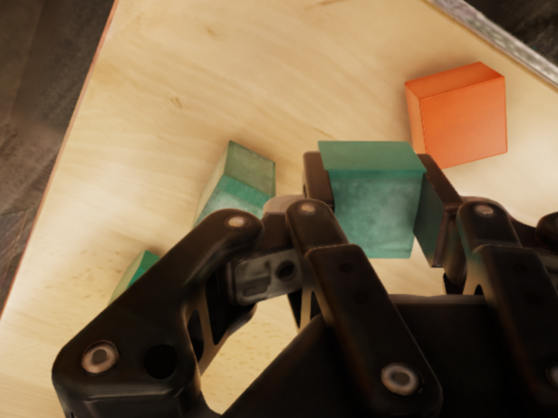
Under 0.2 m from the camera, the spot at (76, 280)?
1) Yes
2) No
2) No

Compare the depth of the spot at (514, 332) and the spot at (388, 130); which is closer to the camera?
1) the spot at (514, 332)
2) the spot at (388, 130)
1) the spot at (514, 332)

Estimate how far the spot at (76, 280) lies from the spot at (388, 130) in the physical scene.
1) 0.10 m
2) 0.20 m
2) 0.20 m

